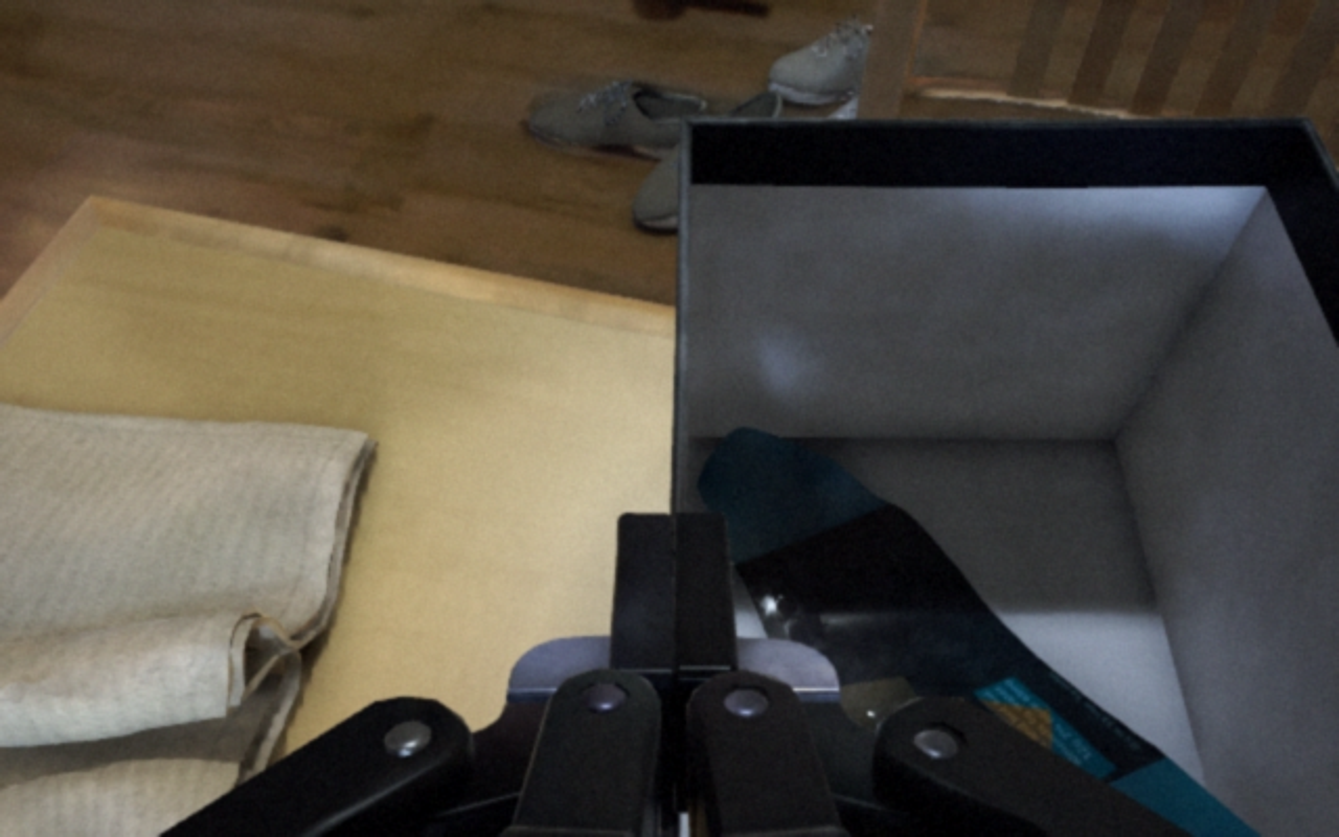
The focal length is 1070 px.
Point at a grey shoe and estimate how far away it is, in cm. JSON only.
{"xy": [588, 118], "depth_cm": 161.0}
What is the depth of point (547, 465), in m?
0.382
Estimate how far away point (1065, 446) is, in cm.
28.7
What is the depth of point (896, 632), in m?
0.255
